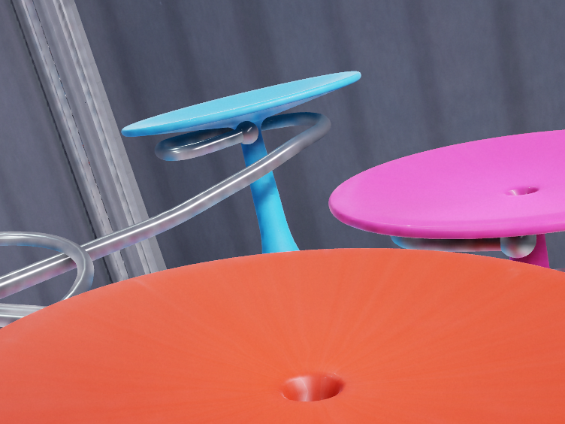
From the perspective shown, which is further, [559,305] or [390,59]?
[390,59]

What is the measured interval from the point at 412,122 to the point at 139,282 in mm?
457

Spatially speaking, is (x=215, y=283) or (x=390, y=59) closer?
(x=215, y=283)

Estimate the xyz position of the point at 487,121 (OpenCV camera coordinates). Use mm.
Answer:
(142, -63, 519)

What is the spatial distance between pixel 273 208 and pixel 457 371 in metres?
0.167

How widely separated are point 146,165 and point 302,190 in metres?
0.141

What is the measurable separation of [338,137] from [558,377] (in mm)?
503

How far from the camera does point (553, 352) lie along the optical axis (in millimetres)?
75

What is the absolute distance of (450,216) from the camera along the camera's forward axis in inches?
4.96

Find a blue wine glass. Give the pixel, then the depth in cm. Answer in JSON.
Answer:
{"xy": [272, 95], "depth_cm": 25.6}

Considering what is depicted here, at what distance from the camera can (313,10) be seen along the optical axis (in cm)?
53.1

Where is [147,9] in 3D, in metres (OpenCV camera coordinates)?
(-0.102, -0.154, 0.582)

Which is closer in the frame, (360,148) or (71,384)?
(71,384)

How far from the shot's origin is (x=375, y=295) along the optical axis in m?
0.097

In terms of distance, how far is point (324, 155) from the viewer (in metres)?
0.578

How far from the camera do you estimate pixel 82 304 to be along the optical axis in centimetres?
9.6

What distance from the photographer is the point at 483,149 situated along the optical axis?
175mm

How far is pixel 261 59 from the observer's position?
0.563 m
